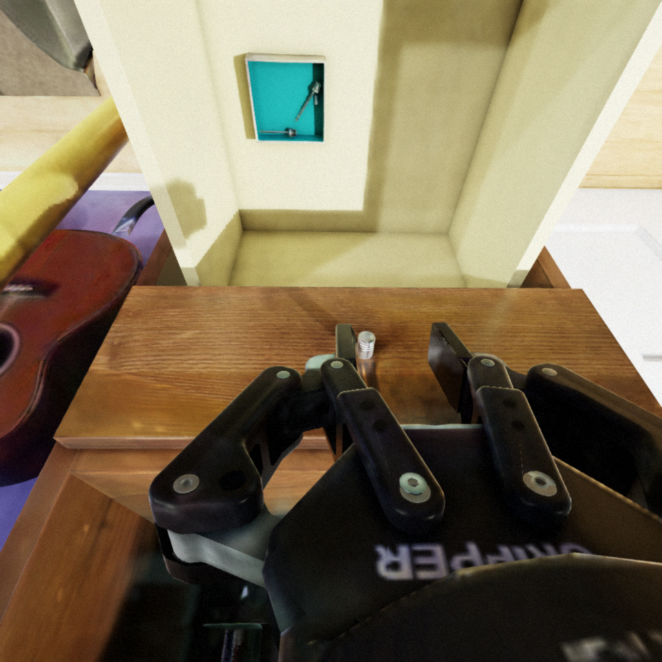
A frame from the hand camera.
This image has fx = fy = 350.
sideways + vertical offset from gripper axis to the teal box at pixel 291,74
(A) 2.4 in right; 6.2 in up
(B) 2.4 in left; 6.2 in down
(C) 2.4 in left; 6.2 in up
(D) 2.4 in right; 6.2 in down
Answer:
(C) 2.4 in left; 6.2 in up
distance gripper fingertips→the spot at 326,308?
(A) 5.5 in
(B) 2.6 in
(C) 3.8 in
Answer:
(C) 3.8 in
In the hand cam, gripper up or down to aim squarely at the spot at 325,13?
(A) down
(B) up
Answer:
(B) up
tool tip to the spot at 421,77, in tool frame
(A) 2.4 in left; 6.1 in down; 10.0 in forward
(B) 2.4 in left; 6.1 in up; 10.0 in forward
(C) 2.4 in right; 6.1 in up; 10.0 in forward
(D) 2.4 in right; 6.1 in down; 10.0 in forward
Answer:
(C) 2.4 in right; 6.1 in up; 10.0 in forward
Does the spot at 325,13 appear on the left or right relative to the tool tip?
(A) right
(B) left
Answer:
(B) left
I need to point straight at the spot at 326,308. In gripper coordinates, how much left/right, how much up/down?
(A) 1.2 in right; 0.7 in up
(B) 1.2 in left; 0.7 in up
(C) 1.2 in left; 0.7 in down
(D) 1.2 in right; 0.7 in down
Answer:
(C) 1.2 in left; 0.7 in down
